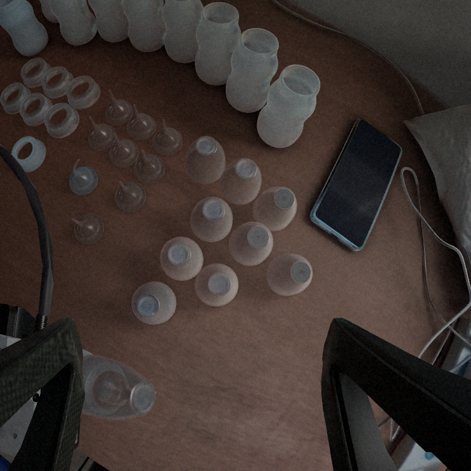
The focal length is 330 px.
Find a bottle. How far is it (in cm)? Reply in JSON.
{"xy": [24, 18], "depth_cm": 31.1}
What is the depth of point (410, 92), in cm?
37.7
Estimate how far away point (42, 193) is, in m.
0.35
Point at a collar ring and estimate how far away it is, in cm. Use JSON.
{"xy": [52, 89], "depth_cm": 35.2}
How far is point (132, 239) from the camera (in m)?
0.34
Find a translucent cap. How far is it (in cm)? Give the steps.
Position in the image: (281, 274)
Endpoints: (289, 253), (289, 295)
Size in pixels = 295 − 253 = 42 px
Physical size ≈ 4.2 cm
Depth = focal length × physical size ÷ size in pixels = 330 × 4.2 ÷ 42 = 33.0 cm
